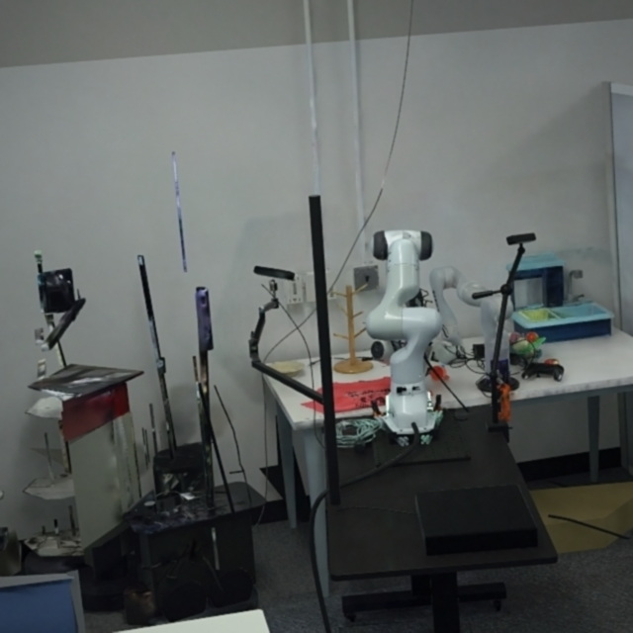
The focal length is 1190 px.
closer: the wooden mug tree located at (344, 368) or the point at (398, 497) = point at (398, 497)
the point at (312, 453) vs the point at (276, 519) closest = point at (312, 453)
range to the point at (584, 354) (feet) = 15.9
